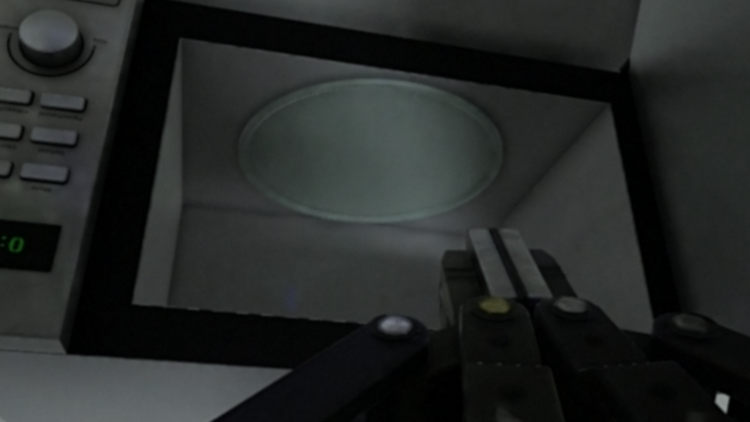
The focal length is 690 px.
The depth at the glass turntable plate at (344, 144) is 534 millimetres.
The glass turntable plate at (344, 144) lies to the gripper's left.
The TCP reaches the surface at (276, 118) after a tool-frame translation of 99 millimetres left, 44 millimetres down and 340 millimetres forward.
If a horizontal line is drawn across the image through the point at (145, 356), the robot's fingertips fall above it.
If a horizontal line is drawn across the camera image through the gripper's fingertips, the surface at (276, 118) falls above it.
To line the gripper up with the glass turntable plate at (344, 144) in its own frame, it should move 50 millimetres left and 71 millimetres down.
